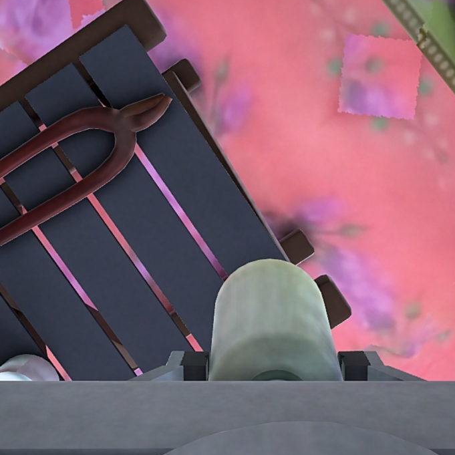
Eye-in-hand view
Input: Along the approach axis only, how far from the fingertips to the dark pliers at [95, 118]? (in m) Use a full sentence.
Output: For the fingertips to be even with the dark pliers, the arm must advance 0.114 meters.
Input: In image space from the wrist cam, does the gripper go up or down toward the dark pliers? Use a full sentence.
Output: In the wrist camera image, pointing straight at the dark pliers requires the gripper to move up.
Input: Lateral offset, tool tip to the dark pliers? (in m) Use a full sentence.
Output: The TCP must translate sideways to align with the dark pliers, by 0.102 meters left.
